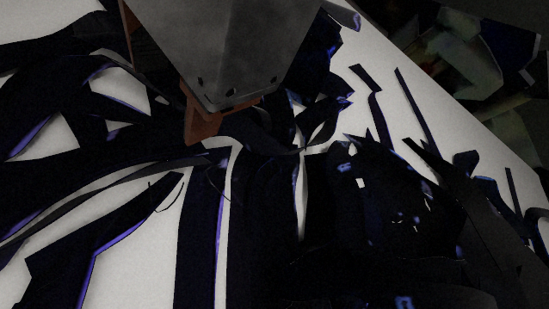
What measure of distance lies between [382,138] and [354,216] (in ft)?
0.906

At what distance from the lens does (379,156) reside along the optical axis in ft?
1.358

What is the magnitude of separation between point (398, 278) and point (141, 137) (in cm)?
31.4

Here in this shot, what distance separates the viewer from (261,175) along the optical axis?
0.300 metres

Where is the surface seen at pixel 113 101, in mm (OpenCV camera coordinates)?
(-187, -61, 250)

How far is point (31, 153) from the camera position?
209mm

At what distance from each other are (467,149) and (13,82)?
97.9 cm

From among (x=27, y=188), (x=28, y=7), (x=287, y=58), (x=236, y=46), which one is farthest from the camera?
(x=28, y=7)

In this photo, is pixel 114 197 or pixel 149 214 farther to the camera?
pixel 114 197

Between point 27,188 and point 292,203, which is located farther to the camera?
point 292,203

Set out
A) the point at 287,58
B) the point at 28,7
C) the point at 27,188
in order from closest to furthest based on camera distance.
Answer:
1. the point at 287,58
2. the point at 27,188
3. the point at 28,7

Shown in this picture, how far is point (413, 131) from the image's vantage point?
22.42 inches

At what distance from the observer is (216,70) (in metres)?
0.078

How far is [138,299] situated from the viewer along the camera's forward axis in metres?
0.198

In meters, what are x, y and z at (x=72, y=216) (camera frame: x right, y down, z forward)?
(-0.189, 0.058, 0.203)

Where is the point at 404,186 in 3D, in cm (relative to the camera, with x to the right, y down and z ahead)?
(26.9, 6.6, 44.3)

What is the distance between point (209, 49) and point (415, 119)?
2.219 ft

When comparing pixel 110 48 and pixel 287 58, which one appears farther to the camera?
pixel 110 48

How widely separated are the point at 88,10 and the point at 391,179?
57.2 centimetres

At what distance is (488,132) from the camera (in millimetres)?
830

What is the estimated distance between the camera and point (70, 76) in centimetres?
23.5

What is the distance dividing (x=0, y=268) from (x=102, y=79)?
0.209 metres

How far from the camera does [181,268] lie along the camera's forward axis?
22.0cm
